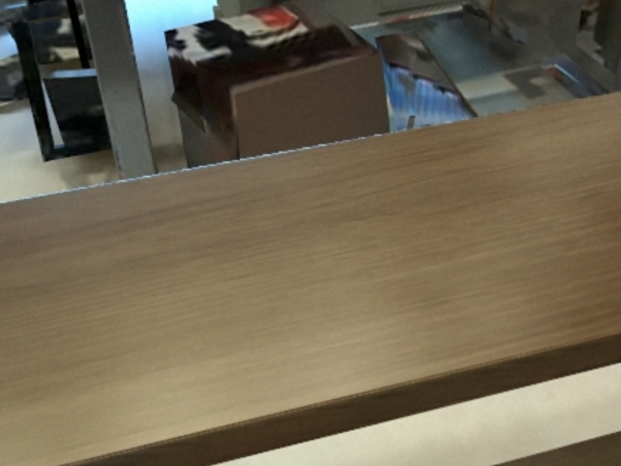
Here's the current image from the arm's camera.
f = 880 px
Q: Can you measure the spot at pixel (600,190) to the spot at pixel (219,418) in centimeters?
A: 18.3 centimeters
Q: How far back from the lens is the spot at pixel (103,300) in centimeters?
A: 31.1 centimeters
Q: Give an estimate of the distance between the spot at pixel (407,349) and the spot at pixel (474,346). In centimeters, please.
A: 2.2 centimeters
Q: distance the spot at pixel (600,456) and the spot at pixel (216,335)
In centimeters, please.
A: 21.0 centimeters
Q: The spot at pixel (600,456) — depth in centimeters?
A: 40.0 centimeters
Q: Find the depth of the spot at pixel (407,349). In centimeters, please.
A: 28.3 centimeters
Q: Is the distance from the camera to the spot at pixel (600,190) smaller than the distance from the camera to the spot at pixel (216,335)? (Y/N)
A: N
